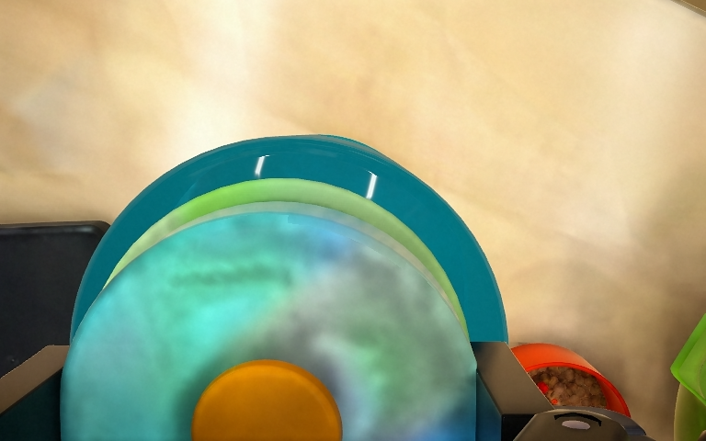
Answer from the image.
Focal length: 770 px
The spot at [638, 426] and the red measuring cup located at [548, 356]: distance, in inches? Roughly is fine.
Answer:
11
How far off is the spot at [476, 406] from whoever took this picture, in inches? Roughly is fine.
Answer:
5
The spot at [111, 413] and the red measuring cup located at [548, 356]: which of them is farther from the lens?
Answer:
red measuring cup located at [548, 356]
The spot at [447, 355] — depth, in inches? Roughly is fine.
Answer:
5
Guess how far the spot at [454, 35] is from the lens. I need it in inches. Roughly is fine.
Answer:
15
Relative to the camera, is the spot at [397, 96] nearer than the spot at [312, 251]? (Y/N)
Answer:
N.
